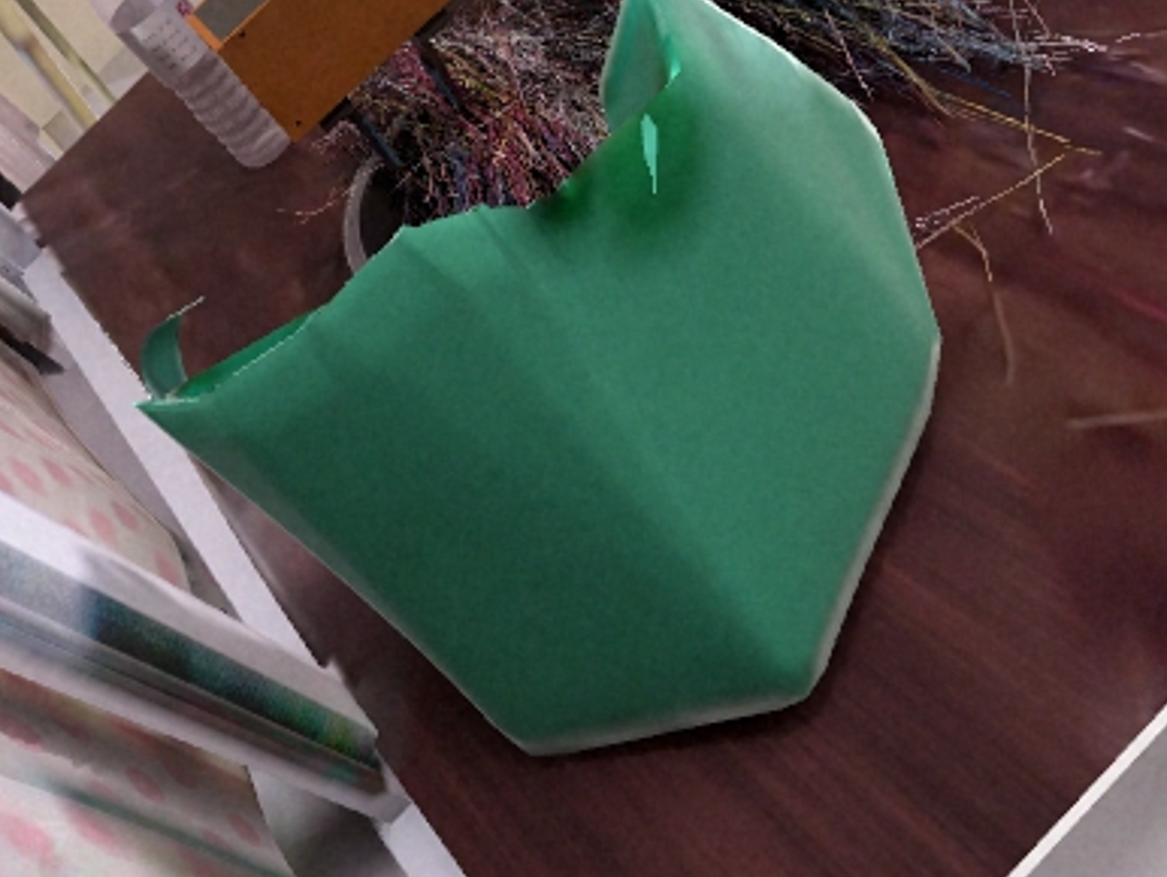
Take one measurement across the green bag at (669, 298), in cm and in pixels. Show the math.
True span ≈ 30.9 cm
Endpoints: (385, 619), (846, 99)
Span in pixels = √((846 - 385)² + (619 - 99)²) = 695 px
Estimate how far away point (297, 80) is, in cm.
68.3
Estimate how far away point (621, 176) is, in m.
0.356
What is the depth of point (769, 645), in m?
0.459
